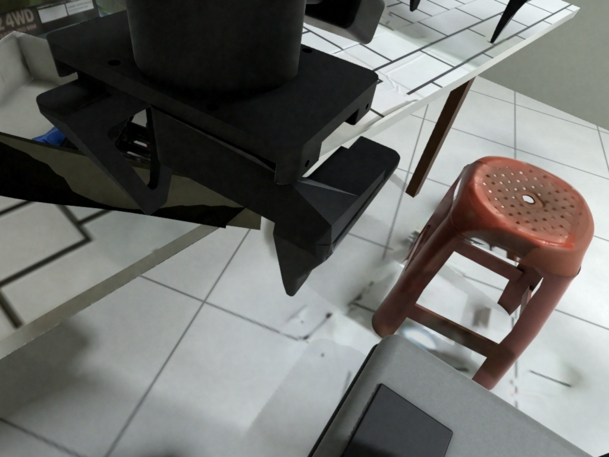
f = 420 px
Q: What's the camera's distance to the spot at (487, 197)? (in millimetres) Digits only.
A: 803
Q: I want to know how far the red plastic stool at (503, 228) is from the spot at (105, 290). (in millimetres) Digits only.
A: 673
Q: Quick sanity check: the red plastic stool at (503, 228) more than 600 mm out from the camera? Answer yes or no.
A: yes
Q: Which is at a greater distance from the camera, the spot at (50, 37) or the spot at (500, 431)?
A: spot at (500, 431)
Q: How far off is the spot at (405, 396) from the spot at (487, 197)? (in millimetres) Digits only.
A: 408
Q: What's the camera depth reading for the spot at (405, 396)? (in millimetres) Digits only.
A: 783
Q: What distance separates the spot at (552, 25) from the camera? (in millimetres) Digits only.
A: 864
